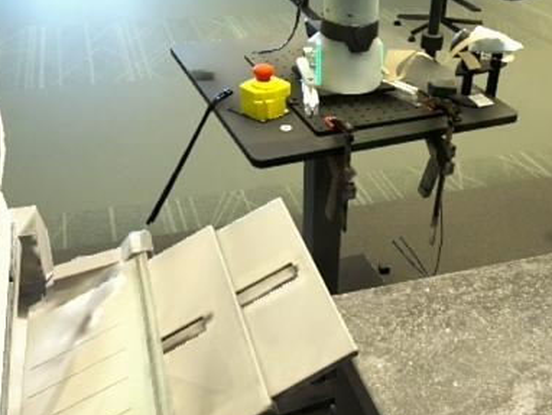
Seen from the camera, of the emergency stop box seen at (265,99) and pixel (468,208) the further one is pixel (468,208).
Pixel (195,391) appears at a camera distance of 0.69 meters.
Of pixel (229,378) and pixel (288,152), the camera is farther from pixel (288,152).
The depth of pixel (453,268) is 2.27 meters.
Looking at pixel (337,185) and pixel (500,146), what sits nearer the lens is pixel (337,185).
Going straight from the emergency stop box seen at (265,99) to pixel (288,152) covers 0.15 meters.
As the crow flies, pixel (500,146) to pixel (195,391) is 2.69 meters.
